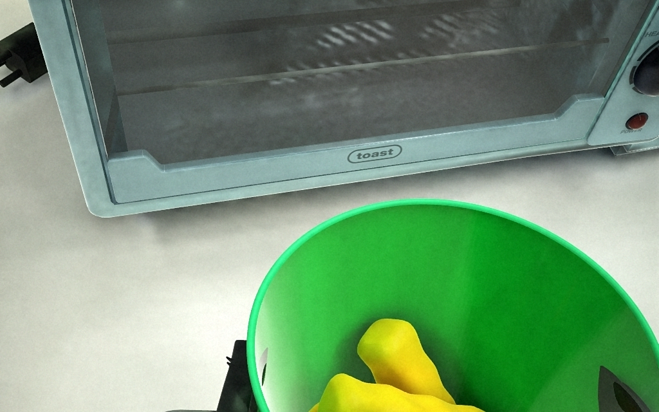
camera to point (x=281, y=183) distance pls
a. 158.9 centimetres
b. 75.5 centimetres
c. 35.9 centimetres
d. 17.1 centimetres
c

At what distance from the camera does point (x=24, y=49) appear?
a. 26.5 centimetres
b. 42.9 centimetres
b

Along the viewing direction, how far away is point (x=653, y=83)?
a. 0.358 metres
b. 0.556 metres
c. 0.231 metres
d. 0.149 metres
a

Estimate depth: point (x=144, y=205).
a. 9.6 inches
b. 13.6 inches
b

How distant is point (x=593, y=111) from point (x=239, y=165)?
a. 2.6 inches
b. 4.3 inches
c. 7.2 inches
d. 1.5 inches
c

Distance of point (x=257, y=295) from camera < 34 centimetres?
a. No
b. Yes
b

